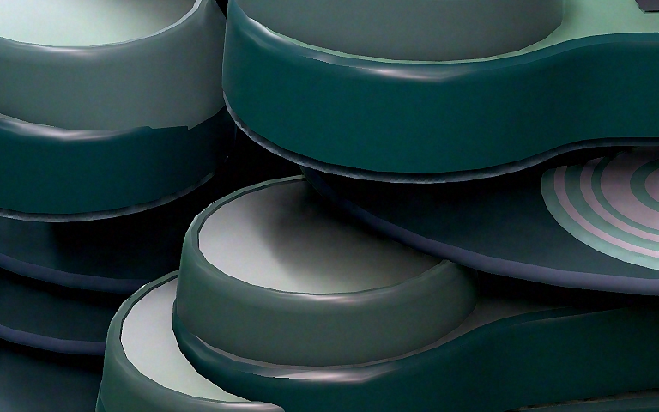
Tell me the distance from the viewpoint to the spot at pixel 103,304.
0.707 meters
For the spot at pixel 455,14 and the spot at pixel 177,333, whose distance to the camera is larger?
The spot at pixel 177,333
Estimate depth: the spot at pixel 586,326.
0.613 meters
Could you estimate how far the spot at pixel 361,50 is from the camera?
0.541 meters
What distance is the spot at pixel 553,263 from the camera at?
0.592 meters
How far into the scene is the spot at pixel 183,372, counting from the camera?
0.606 meters
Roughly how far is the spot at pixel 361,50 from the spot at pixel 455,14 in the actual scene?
0.023 meters
